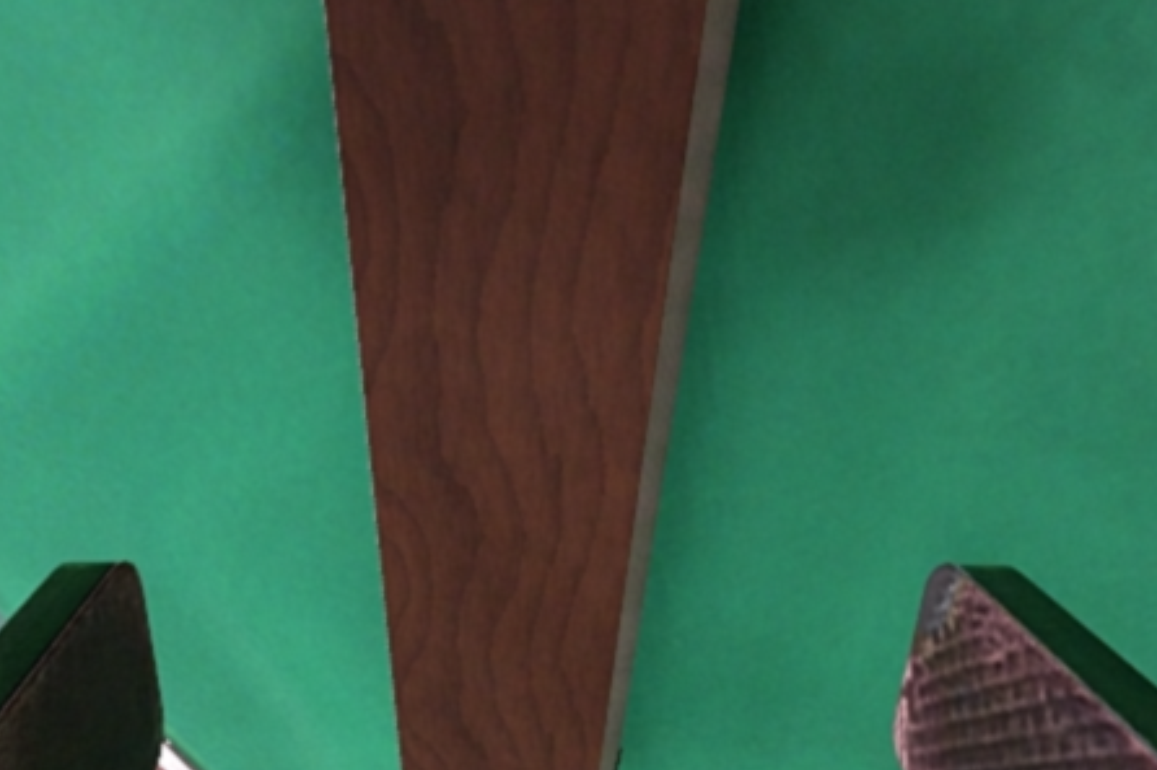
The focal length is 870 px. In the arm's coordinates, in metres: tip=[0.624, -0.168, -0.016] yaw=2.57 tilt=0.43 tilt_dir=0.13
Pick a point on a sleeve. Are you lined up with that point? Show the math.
Sleeve: at (478, 312)
Going straight down, the gripper lands at: (612, 413)
Offset right in the picture ≈ -0.019 m
Offset up in the picture ≈ 0.011 m
Picture right, in the arm's axes = (cos(yaw), sin(yaw)) = (cos(2.57), sin(2.57)) = (-0.841, 0.541)
Picture up, in the arm's axes = (-sin(yaw), cos(yaw)) = (-0.541, -0.841)
Move = offset right · picture right + offset up · picture up = -0.019 · (-0.841, 0.541) + 0.011 · (-0.541, -0.841) = (0.010, -0.020) m
New position = tip + move = (0.624, -0.168) + (0.010, -0.020) = (0.634, -0.188) m
Distance to move = √(0.010² + (-0.020)²) = 0.022 m
Lined up (within 0.02 m)? 0.022 ≥ 0.02, so no
